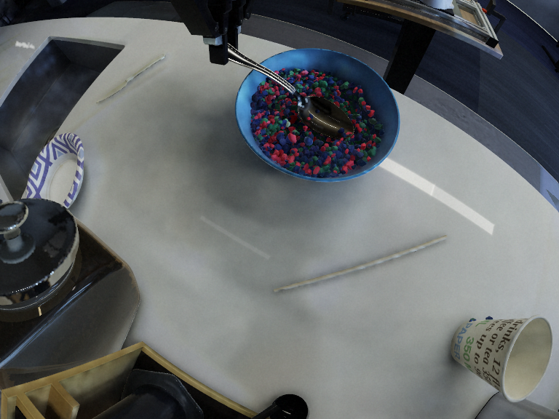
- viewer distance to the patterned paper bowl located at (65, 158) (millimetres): 318
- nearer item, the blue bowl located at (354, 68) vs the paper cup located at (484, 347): paper cup
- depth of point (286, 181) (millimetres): 294
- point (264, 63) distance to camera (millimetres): 264
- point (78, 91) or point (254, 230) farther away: point (78, 91)
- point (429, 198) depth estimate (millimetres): 283
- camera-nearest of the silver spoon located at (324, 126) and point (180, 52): silver spoon located at (324, 126)
